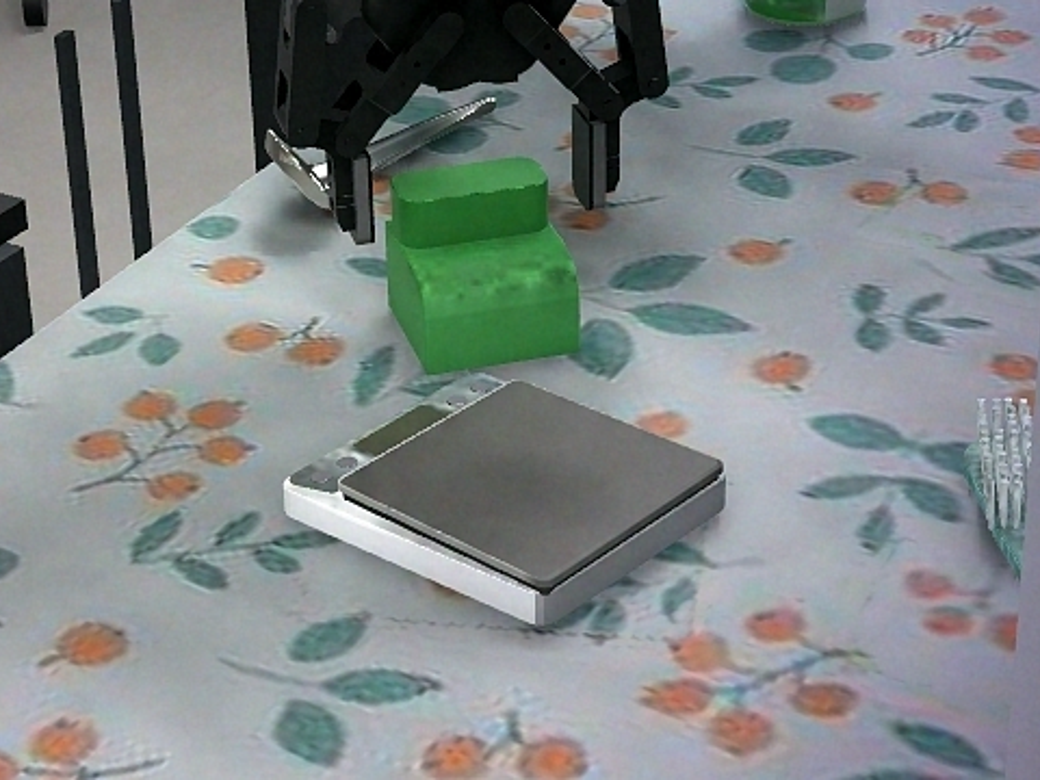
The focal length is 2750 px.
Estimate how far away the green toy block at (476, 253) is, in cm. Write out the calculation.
Real span ≈ 8.2 cm
Opposite edges: (463, 164), (494, 366)
Apparent span = √((494 - 463)² + (366 - 164)²) = 204 px
Distance = focal length × real span / apparent span = 2750 × 8.2 / 204 = 110.5 cm
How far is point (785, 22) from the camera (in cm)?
134.1
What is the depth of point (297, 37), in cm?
99.7
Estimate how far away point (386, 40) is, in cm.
100.9
